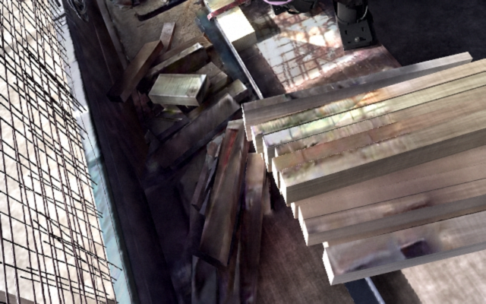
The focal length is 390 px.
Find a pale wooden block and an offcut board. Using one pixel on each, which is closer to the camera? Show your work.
Pale wooden block: pixel (241, 40), depth: about 104.9 cm
Offcut board: pixel (235, 140), depth: about 88.3 cm
Comparison: 88.3 < 104.9
Closer to the camera: offcut board
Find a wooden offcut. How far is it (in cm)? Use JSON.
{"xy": [223, 79], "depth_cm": 97.2}
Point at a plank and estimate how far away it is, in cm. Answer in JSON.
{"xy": [291, 123], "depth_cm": 68.6}
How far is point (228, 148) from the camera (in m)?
0.88
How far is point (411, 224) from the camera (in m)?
0.68
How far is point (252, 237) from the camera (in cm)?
77.8
